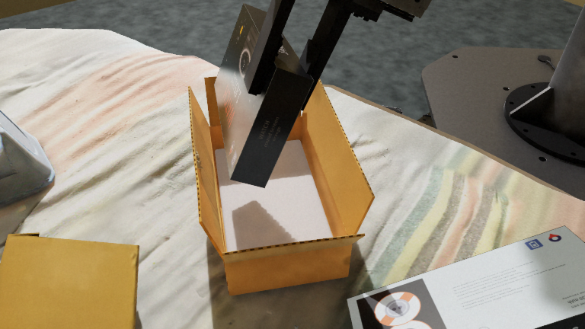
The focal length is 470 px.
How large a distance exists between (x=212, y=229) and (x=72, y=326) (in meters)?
0.13

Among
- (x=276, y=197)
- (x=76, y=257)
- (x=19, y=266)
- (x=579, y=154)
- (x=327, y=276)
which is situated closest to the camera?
(x=19, y=266)

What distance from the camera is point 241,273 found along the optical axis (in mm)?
430

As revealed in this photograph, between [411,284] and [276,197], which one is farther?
[276,197]

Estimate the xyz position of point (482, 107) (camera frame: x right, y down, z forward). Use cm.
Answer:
(37.2, -11.1, 92.2)

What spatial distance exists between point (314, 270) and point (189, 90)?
0.773 feet

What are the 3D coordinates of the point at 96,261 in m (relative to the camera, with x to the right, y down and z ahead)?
(-0.168, 0.083, 0.404)

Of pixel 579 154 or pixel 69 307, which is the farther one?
pixel 579 154

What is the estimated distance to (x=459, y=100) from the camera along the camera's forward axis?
93.9cm

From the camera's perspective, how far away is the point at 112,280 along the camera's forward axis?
15.68 inches

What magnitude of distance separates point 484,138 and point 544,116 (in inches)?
5.02

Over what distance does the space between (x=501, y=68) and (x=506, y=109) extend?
6.95 inches

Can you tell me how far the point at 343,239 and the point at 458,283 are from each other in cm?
10.3

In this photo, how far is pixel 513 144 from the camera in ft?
2.76

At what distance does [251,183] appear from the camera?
36.2 cm

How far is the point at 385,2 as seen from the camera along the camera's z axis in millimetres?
323

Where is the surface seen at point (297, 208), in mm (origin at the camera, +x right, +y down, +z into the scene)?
(5, 47, 510)

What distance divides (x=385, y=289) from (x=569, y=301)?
5.54 inches

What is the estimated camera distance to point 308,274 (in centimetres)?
45.2

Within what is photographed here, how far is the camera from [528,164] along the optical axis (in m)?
0.80

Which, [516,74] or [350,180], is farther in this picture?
[516,74]

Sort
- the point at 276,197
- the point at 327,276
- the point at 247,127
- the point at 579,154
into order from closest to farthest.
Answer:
1. the point at 247,127
2. the point at 327,276
3. the point at 276,197
4. the point at 579,154

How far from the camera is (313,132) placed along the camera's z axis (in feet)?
1.75
